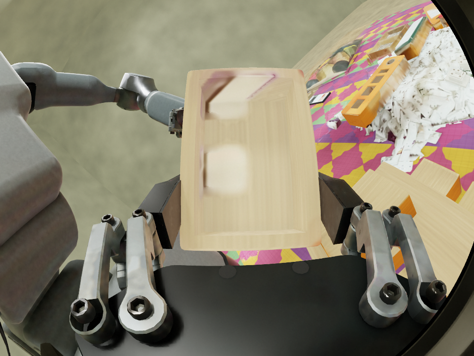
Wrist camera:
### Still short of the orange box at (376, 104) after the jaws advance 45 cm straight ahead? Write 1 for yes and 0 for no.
0

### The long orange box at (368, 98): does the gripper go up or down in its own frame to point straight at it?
To aim directly at the long orange box at (368, 98), the end effector must shift, in its own frame, up.

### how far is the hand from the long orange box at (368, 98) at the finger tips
Around 42.0 cm to the long orange box at (368, 98).

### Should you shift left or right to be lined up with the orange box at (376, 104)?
Confirmed: right.

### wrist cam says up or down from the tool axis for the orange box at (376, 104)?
The gripper should go up.

